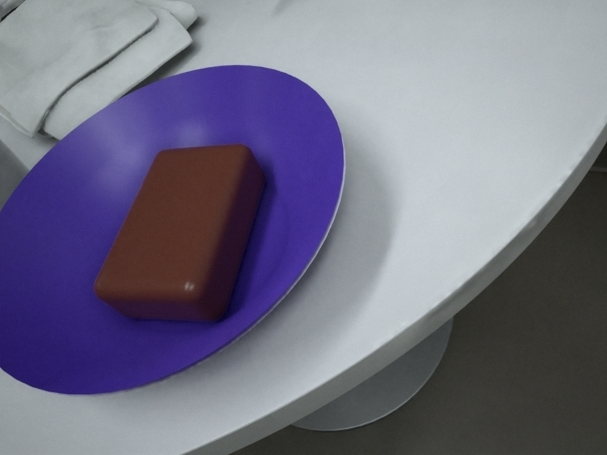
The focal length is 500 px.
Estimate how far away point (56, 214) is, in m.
0.296
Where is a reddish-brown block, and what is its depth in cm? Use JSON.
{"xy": [194, 255], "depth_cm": 24.2}
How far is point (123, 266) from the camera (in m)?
0.250
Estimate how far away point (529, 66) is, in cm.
31.3
